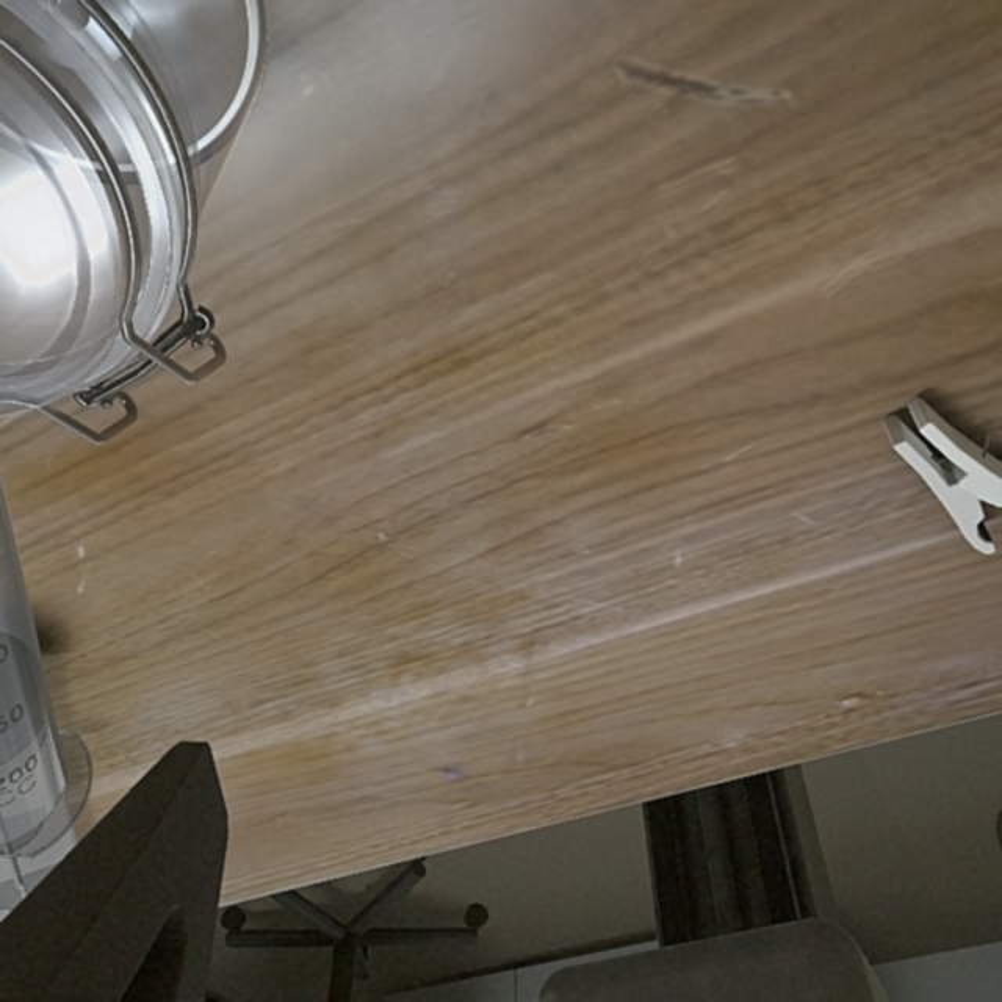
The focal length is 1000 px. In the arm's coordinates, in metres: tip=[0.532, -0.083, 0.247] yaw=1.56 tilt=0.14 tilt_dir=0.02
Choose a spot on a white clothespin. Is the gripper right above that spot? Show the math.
White clothespin: at (971, 470)
Spot straight below the gripper: (551, 121)
Offset right in the image ≈ 0.117 m
Offset up in the image ≈ -0.093 m
Image right, in the arm's axes = (cos(yaw), sin(yaw)) = (cos(1.56), sin(1.56)) = (0.011, 1.000)
Image up, in the arm's axes = (-sin(yaw), cos(yaw)) = (-1.000, 0.011)
Move = offset right × image right + offset up × image up = 0.117 × (0.011, 1.000) + (-0.093) × (-1.000, 0.011) = (0.094, 0.116) m
Target = tip + move = (0.532, -0.083) + (0.094, 0.116) = (0.626, 0.033) m
Distance to move = √(0.094² + 0.116²) = 0.149 m
Lined up (within 0.02 m)? 0.149 ≥ 0.02, so no
